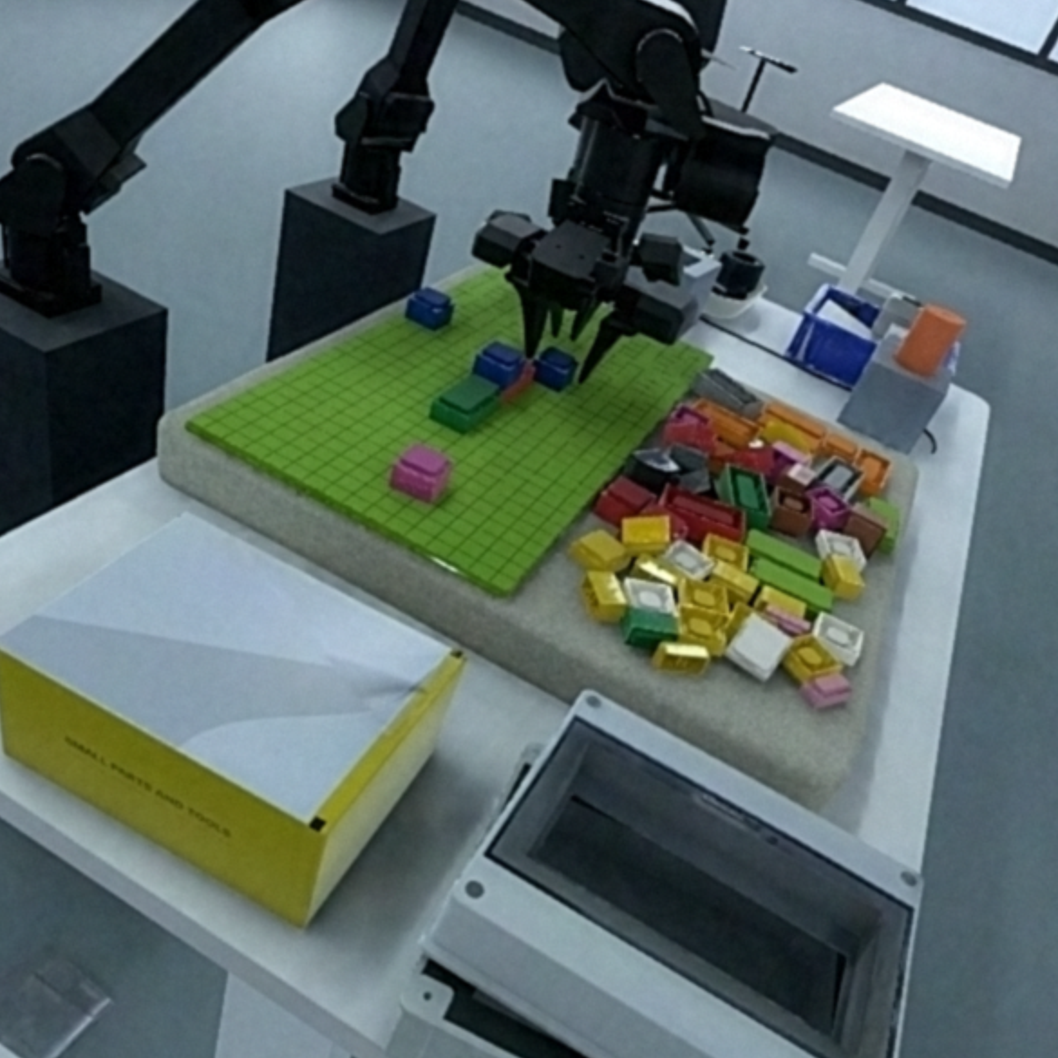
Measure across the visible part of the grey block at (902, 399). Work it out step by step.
True span ≈ 9.0 cm
Edges: (859, 378), (933, 415)
Span in pixels = √((933 - 859)² + (415 - 378)²) = 83 px
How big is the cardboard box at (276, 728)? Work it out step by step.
True span ≈ 19.5 cm
Edges: (56, 598), (397, 800)
Span in pixels = √((397 - 56)² + (800 - 598)²) = 396 px
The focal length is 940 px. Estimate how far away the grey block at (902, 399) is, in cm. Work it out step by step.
Distance = focal length · true span / span in pixels = 940 · 9.0 / 83 = 101.9 cm
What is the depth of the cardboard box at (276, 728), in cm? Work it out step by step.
Distance = focal length · true span / span in pixels = 940 · 19.5 / 396 = 46.3 cm
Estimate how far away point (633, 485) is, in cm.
70.3
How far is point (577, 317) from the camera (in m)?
0.879
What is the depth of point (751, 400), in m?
0.896
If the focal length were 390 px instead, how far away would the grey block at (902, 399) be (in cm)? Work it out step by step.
Distance = focal length · true span / span in pixels = 390 · 9.0 / 83 = 42.3 cm
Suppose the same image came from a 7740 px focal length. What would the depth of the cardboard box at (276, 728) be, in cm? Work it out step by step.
Distance = focal length · true span / span in pixels = 7740 · 19.5 / 396 = 381.1 cm
